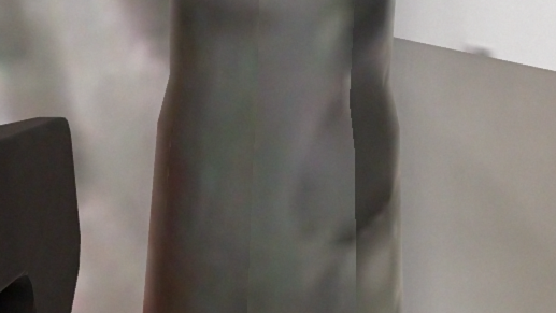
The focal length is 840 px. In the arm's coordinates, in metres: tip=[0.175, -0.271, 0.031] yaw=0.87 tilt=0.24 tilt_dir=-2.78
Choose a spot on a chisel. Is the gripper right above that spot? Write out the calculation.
Chisel: at (274, 267)
Going straight down, the gripper lands at: (363, 98)
Error right in the image ≈ -0.009 m
Error up in the image ≈ -0.018 m
Image right, in the arm's axes = (cos(yaw), sin(yaw)) = (cos(0.87), sin(0.87)) = (0.645, 0.764)
Image up, in the arm's axes = (-sin(yaw), cos(yaw)) = (-0.764, 0.645)
Move = error right × image right + error up × image up = -0.009 × (0.645, 0.764) + (-0.018) × (-0.764, 0.645) = (0.008, -0.018) m
Goal = tip + move = (0.175, -0.271) + (0.008, -0.018) = (0.183, -0.289) m
Length of the move = √(0.008² + (-0.018)²) = 0.01970 m
Lined up (within 0.02 m)? 0.01970 < 0.02, so yes
